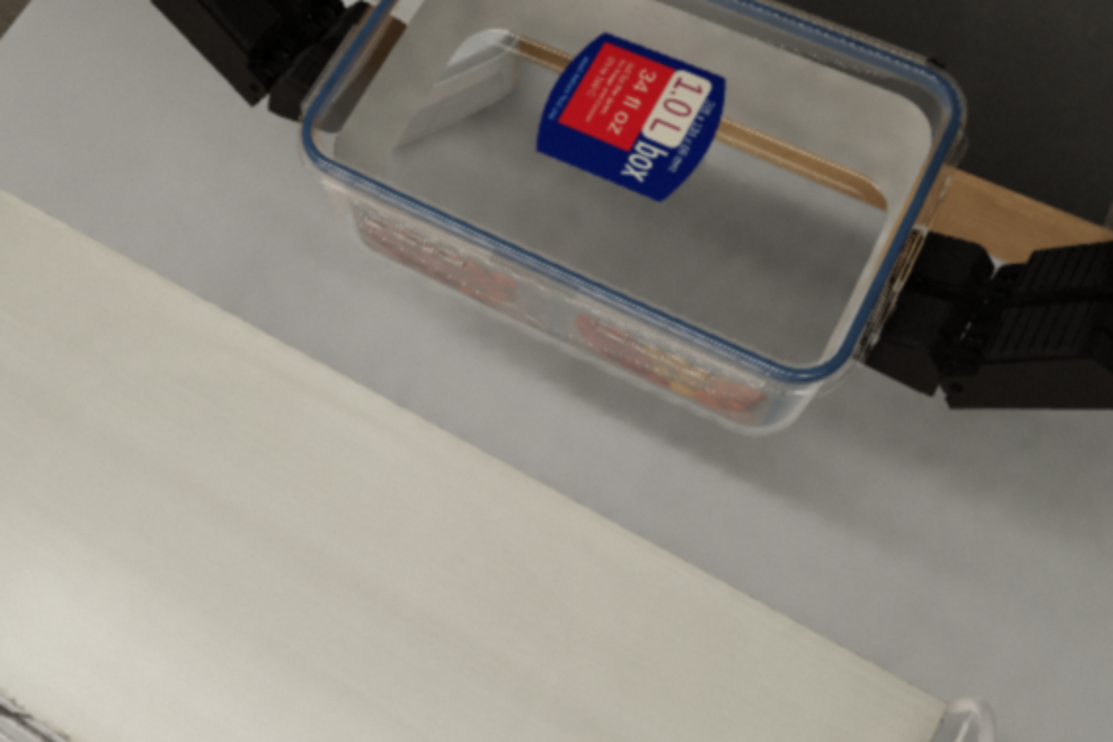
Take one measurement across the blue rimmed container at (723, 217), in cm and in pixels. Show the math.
Actual span ≈ 19.4 cm
Edges: (343, 41), (913, 262)
Apparent span = √((913 − 343)² + (262 − 41)²) = 611 px
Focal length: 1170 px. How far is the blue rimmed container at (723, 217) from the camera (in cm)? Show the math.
Distance = focal length × actual span ÷ apparent span = 1170 × 19.4 ÷ 611 = 37.1 cm
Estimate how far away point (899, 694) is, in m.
0.347
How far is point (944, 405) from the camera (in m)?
0.580
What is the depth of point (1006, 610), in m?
0.544
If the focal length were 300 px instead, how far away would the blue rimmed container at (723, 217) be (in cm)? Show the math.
Distance = focal length × actual span ÷ apparent span = 300 × 19.4 ÷ 611 = 9.5 cm
